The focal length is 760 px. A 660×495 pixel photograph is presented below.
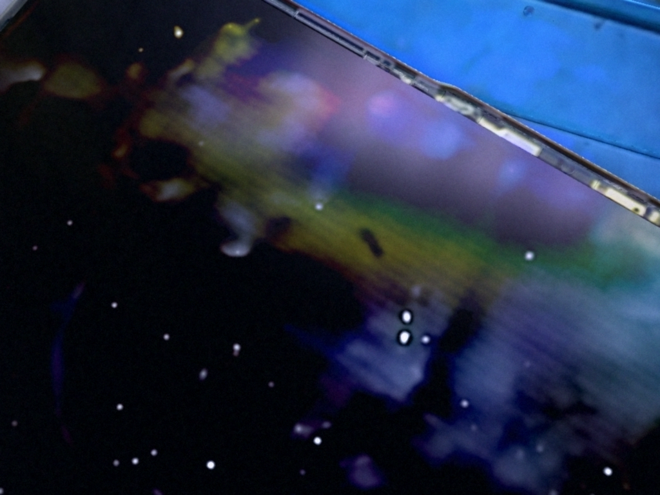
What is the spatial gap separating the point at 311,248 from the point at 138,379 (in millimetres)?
53

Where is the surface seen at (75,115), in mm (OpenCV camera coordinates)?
(-68, -35, 203)

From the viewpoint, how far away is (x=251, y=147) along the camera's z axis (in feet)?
0.65

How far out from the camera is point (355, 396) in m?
0.18

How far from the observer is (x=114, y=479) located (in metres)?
0.18

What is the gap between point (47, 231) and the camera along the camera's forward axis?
19.4 centimetres

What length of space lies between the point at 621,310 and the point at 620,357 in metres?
0.01

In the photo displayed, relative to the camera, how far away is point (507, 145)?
0.642 feet

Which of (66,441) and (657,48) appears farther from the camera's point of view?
(657,48)

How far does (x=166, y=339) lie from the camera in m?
0.18

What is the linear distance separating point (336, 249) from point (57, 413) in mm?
78

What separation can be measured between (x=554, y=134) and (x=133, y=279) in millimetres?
118

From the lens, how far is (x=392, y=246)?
189mm

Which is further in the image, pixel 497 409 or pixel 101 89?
pixel 101 89

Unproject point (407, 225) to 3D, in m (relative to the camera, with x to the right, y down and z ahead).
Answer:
(0.019, -0.006, 0.191)

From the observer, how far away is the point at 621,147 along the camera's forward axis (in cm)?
20.4

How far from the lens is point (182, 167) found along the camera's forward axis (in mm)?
198

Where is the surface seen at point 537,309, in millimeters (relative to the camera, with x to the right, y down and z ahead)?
(50, 15, 183)

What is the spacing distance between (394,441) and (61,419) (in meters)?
0.08

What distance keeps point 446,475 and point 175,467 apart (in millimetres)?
63

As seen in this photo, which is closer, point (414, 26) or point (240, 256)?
point (240, 256)
